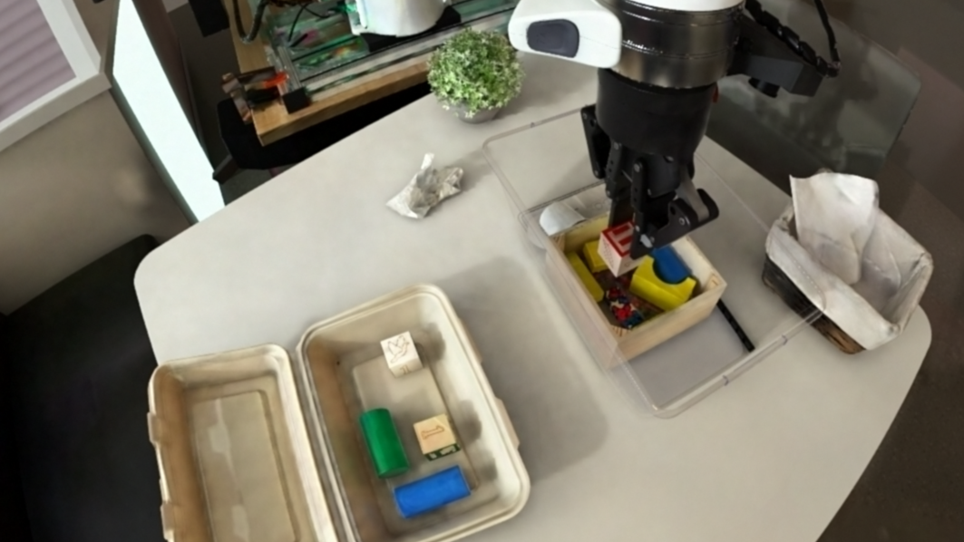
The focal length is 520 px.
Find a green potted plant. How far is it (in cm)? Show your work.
Pixel: (468, 75)
Endpoints: (447, 39), (500, 107)
Size in the image = √((500 − 447)² + (107 − 39)²) = 86 px
Real size ≈ 11.8 cm
Distance from the camera = focal length × real size / size in the image = 520 × 11.8 / 86 = 71.3 cm
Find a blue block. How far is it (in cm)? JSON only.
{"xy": [440, 494], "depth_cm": 38.8}
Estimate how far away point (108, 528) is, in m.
0.606
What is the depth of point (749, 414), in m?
0.428
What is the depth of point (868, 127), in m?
0.754
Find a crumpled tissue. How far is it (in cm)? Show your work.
Pixel: (428, 194)
Endpoints: (407, 216), (446, 168)
Size in the image = √((446 − 407)² + (216 − 168)²) = 62 px
Real size ≈ 7.7 cm
Distance from the camera = focal length × real size / size in the image = 520 × 7.7 / 62 = 64.6 cm
